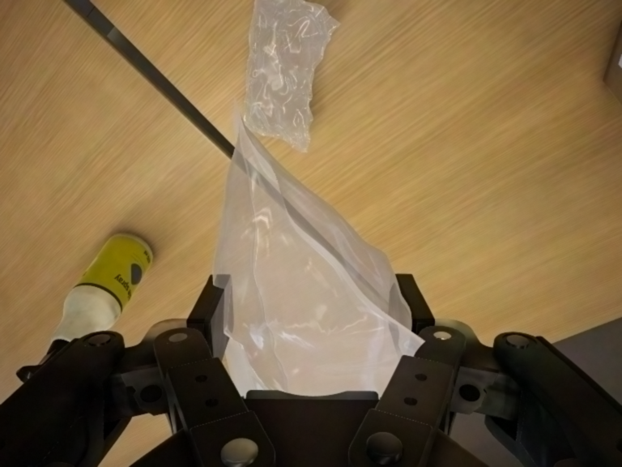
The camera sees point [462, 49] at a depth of 54.2 cm.
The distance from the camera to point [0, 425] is 10.7 cm.
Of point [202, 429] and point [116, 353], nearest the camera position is point [202, 429].
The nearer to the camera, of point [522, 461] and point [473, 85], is point [522, 461].
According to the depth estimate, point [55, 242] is 78.5 cm from the camera.
